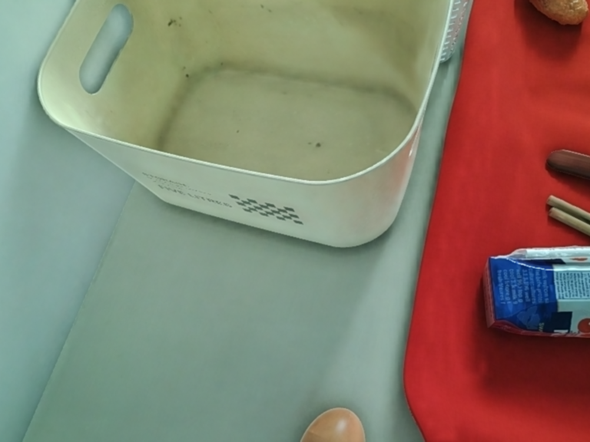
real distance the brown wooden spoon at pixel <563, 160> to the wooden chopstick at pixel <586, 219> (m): 0.048
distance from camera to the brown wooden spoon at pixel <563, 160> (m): 0.361
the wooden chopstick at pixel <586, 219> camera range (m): 0.344
